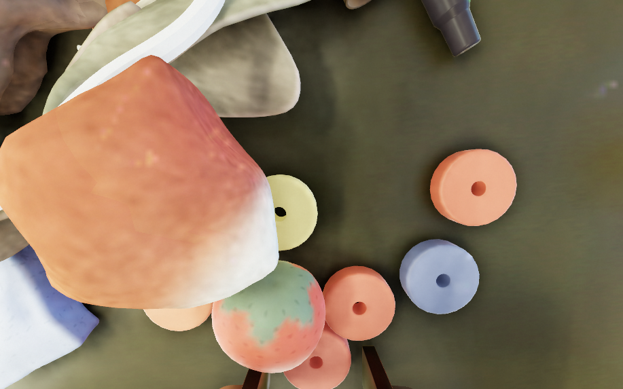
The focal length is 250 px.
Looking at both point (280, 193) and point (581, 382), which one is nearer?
point (280, 193)

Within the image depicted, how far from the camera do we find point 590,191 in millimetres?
129

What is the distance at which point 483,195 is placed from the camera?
0.385 ft

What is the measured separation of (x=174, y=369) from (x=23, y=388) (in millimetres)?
88

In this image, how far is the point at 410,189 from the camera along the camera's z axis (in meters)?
0.129

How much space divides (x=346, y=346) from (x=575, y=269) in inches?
5.19

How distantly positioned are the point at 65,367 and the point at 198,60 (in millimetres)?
183

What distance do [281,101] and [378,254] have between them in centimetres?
9.1

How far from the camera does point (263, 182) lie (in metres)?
0.090

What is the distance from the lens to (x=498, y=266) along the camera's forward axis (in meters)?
0.134

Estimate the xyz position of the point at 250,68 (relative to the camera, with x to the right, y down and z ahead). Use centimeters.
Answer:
(-2.4, -5.0, 9.8)

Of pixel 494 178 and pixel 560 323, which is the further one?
pixel 560 323

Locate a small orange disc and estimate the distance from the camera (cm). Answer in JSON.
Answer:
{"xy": [479, 185], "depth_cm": 12.1}

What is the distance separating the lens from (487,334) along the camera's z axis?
0.139m

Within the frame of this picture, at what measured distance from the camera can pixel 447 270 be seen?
0.122 metres

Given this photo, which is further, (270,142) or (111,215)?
(270,142)

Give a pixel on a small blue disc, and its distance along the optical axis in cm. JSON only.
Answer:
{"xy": [443, 285], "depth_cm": 12.5}

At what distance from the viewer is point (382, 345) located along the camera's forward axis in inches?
5.48

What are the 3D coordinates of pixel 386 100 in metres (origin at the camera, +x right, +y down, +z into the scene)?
(0.037, -0.046, 0.123)
